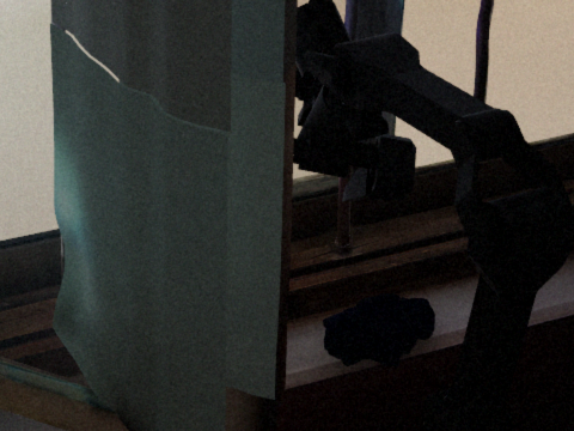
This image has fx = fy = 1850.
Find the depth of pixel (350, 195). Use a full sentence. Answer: From the viewpoint of this photo, pixel (350, 195) is 1.88m away.
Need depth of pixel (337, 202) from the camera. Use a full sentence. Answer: By my estimate, pixel (337, 202) is 2.15m from the camera.
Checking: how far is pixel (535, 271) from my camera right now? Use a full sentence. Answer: Seen from the camera, pixel (535, 271) lies at a depth of 1.51m.
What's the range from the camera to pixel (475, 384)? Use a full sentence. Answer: Relative to the camera, pixel (475, 384) sits at a depth of 1.60m.
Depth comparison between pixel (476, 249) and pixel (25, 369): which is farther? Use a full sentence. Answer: Of pixel (476, 249) and pixel (25, 369), the one with the larger depth is pixel (25, 369).
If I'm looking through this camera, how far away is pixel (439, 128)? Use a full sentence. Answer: The estimated depth of pixel (439, 128) from the camera is 1.56m.
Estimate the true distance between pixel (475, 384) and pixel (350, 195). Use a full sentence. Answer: The direct distance between pixel (475, 384) and pixel (350, 195) works out to 0.34m.
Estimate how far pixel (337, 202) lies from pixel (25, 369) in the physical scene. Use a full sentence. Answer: A straight line from pixel (25, 369) to pixel (337, 202) would be 0.48m long.
